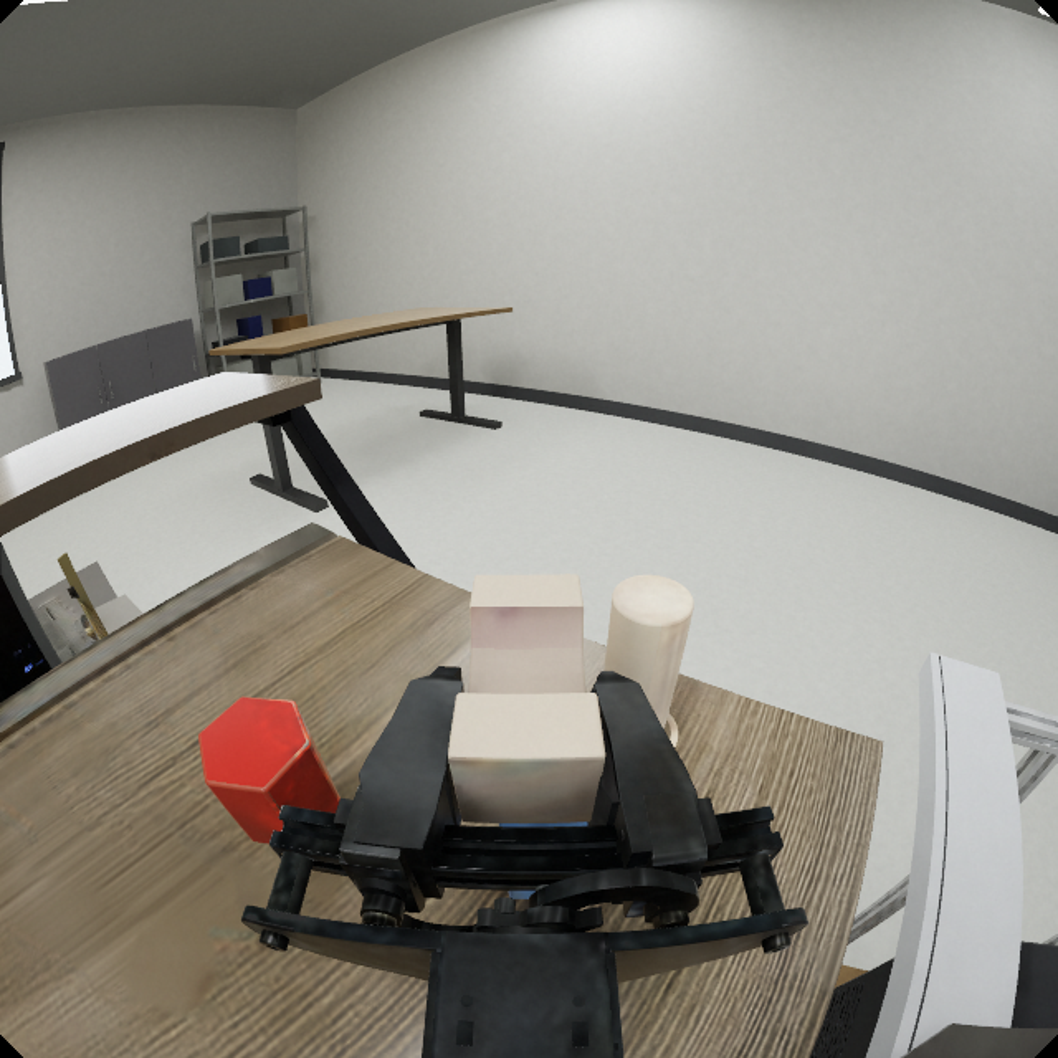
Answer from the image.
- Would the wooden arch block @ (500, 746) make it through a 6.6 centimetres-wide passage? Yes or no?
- Yes
